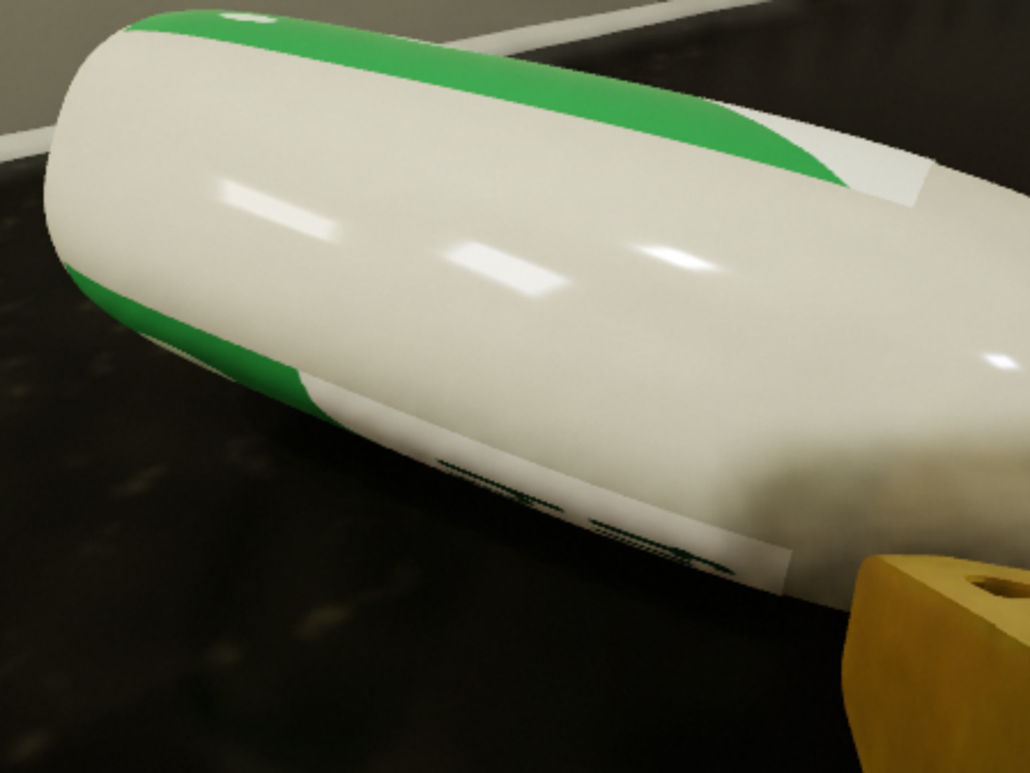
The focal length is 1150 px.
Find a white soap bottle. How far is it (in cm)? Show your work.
Location: (571, 353)
Endpoints: (584, 527), (706, 99)
Span in the image = sqrt((706 - 584)**2 + (527 - 99)**2) = 445 px
Real span ~ 4.1 cm
Distance from the camera = focal length * real span / span in the image = 1150 * 4.1 / 445 = 10.6 cm
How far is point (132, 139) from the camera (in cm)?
11.7
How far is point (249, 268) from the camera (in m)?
0.110
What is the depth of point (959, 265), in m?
0.090
